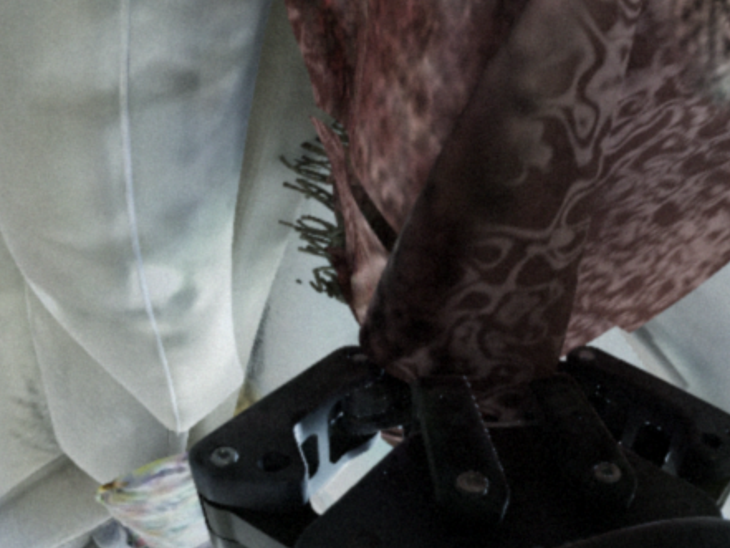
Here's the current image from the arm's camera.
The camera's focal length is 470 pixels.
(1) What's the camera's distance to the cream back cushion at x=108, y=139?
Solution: 0.245 m
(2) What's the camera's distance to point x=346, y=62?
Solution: 0.198 m
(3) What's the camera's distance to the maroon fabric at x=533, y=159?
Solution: 0.071 m
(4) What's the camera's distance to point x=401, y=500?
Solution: 0.075 m
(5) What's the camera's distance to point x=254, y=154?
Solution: 0.442 m
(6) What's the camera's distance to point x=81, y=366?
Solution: 0.672 m
